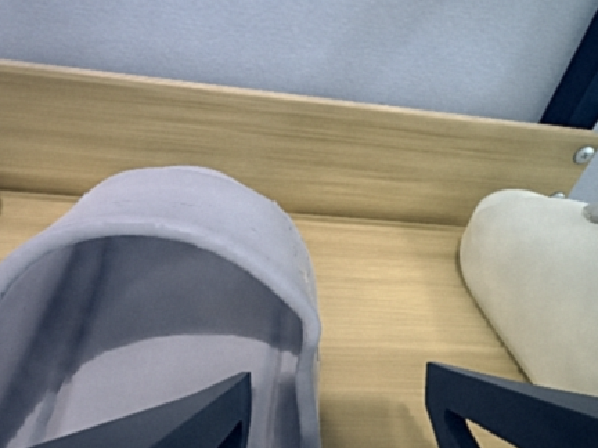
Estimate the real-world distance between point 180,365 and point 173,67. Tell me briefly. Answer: Close to 7.5 inches.
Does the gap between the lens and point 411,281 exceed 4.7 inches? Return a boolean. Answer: true
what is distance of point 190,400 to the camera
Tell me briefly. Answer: 2.7 inches from the camera.
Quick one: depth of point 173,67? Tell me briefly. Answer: Point 173,67 sits about 9.1 inches away.
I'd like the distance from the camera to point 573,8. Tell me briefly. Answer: It's 8.6 inches away.
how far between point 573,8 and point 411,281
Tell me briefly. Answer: About 8.0 inches.
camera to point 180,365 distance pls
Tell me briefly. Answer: Its depth is about 4.8 inches.
